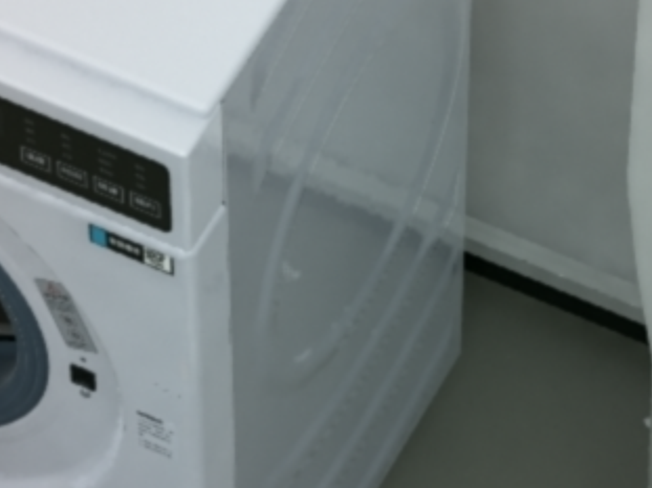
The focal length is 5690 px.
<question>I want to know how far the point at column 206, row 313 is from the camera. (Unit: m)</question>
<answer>4.09 m.</answer>
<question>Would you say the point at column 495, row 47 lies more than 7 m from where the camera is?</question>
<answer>No.</answer>
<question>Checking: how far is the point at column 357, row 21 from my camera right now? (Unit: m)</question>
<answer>4.16 m.</answer>
